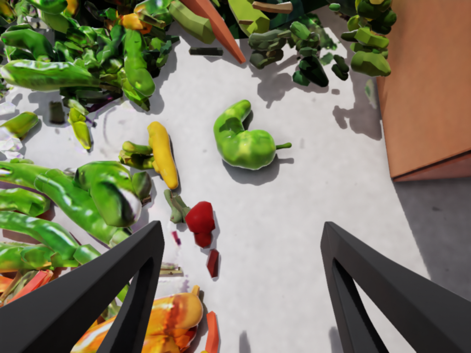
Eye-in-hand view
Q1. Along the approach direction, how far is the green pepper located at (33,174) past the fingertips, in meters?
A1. For the fingertips to be even with the green pepper located at (33,174), the arm must advance 0.121 m.

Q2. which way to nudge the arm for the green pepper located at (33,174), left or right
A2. The green pepper located at (33,174) lies to the gripper's left.

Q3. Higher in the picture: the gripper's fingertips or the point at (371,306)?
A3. The gripper's fingertips are higher in the picture.

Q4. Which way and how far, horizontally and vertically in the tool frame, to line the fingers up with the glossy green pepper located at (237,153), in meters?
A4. To center the glossy green pepper located at (237,153) on the tool axis, the gripper moves 0.003 m to the left and 0.014 m down.

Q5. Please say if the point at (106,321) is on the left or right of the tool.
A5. To center on the point at (106,321), the arm must translate left.

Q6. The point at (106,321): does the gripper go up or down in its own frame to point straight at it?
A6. For pointing at the point at (106,321), the required vertical shift in the gripper's frame is down.

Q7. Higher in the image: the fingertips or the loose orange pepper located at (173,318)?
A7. In the image, the fingertips appear higher than the loose orange pepper located at (173,318).

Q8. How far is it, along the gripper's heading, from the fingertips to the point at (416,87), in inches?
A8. The along-axis distance from the fingertips to the point at (416,87) works out to 3.4 in.

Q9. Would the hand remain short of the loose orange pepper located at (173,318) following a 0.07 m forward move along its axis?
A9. no

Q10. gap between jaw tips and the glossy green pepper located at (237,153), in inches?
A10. From the fingertips, the distance to the glossy green pepper located at (237,153) comes to 4.1 in.

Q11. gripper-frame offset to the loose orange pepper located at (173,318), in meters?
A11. Measured from the fingertips in the gripper frame, the loose orange pepper located at (173,318) lies 0.049 m to the left, 0.113 m down and 0.031 m forward.

